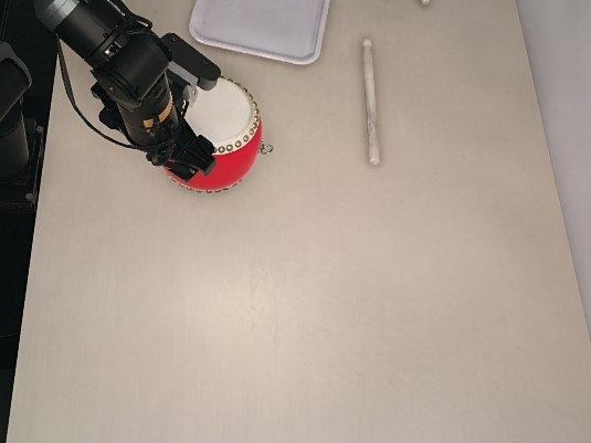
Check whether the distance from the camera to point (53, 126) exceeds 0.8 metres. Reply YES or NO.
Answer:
YES
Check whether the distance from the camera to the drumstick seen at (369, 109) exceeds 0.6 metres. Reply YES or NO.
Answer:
YES
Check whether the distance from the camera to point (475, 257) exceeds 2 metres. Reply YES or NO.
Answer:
NO
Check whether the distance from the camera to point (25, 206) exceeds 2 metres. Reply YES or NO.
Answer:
NO
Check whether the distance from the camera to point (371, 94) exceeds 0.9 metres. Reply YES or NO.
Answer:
YES
